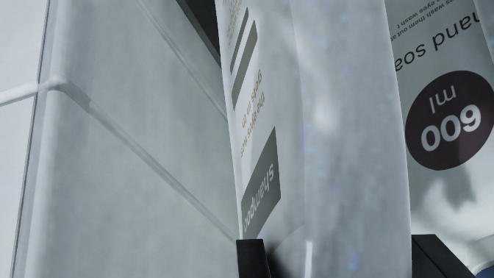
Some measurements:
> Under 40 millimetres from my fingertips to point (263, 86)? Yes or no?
no
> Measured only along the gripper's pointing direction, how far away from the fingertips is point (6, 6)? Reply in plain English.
About 80 millimetres along the axis.
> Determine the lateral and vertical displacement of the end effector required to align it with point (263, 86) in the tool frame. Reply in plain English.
The alignment correction needed for point (263, 86) in the tool frame is 18 millimetres to the left and 47 millimetres up.
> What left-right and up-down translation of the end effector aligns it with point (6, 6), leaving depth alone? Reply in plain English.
You'd go 107 millimetres to the left and 69 millimetres up.
